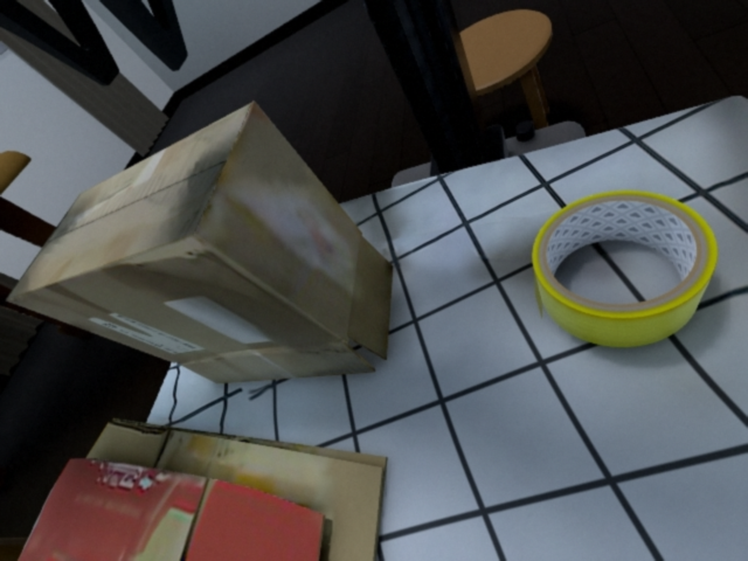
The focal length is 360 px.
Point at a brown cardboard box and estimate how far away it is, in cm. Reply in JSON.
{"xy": [265, 299], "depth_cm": 21.9}
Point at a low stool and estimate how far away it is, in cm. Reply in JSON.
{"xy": [501, 41], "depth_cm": 84.5}
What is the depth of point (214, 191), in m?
0.181
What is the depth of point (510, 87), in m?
1.246
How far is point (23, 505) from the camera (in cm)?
134.1
